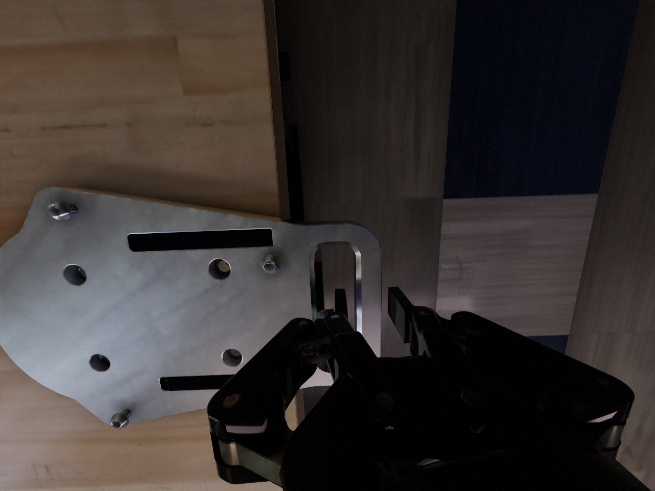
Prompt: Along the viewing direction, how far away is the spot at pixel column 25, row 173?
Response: 6.4 inches.

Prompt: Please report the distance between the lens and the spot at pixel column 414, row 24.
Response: 30.4 inches.

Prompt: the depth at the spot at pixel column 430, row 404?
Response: 2.9 inches.

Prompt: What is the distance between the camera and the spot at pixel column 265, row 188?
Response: 6.6 inches.

